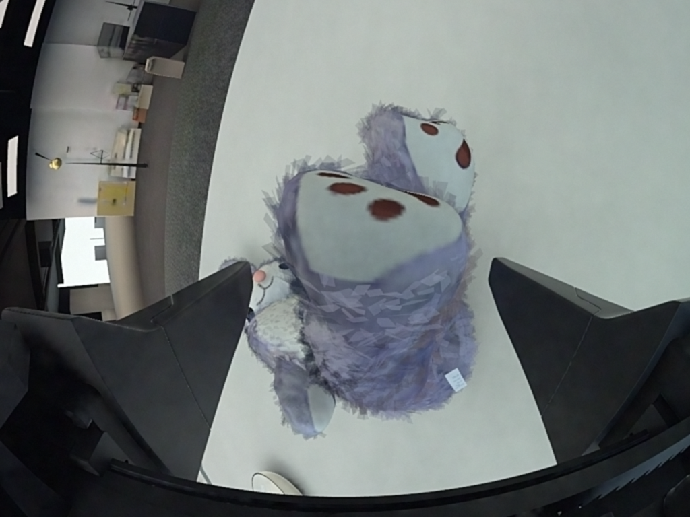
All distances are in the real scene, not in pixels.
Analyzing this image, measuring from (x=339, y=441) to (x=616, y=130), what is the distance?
40.0 cm

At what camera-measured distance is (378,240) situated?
0.076 m

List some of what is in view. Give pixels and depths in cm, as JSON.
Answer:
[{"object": "purple rabbit doll", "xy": [389, 259], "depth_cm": 7.7}]

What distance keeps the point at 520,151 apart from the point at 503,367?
0.153m

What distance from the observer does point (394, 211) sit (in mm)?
80

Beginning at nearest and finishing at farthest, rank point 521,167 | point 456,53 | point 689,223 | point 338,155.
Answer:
point 689,223 < point 521,167 < point 456,53 < point 338,155

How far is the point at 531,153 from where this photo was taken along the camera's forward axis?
0.182 m

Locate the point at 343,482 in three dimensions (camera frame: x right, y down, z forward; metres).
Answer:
(-0.001, 0.286, 0.341)

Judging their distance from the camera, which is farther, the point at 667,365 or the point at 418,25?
the point at 418,25

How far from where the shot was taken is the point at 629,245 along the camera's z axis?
14.0cm

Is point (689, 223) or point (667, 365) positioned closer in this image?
point (667, 365)

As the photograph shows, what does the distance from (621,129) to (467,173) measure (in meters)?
0.124

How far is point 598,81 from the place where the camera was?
139 mm

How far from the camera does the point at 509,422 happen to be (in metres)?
0.199

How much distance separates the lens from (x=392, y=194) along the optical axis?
8.6 cm

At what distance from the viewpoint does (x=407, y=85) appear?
0.246 meters

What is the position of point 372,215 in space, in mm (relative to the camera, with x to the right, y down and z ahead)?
(7, -11, 77)

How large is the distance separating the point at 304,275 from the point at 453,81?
0.719 feet
